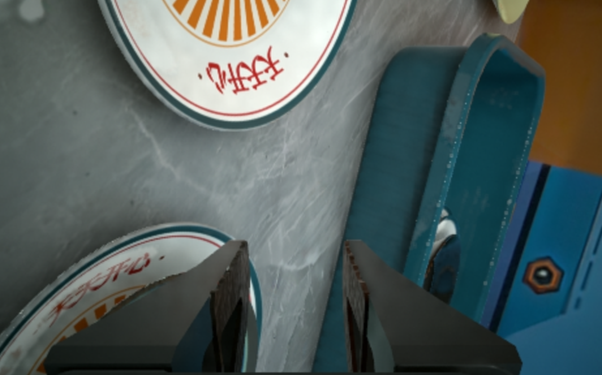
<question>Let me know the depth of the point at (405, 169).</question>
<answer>39.2 cm.</answer>
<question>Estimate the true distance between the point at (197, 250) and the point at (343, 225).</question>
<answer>18.1 cm.</answer>
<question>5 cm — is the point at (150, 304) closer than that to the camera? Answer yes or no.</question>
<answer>No.</answer>
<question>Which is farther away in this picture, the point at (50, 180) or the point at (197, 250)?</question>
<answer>The point at (197, 250).</answer>
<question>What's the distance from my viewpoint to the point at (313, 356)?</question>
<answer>45.2 cm.</answer>
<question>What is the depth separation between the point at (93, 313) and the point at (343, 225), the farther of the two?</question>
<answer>19.1 cm.</answer>
